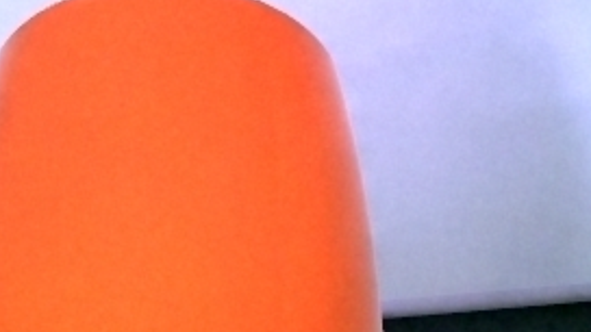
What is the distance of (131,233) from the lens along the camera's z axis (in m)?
0.108

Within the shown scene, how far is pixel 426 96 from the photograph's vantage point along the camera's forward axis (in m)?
0.233

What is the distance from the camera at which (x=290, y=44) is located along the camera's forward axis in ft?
0.411

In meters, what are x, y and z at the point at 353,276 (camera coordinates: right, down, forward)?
(0.004, 0.009, 0.116)

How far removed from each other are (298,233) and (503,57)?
0.128m

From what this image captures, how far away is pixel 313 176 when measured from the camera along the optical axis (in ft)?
0.384

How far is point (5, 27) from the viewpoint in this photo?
231 millimetres

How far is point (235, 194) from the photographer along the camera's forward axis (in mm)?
111

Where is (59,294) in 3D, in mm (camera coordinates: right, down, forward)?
(-17, 9, 106)

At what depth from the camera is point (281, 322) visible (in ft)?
0.351

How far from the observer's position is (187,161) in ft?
0.366

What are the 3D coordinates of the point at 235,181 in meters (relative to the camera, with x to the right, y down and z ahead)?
(-0.004, 0.001, 0.112)

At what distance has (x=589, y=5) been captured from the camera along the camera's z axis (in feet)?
0.773
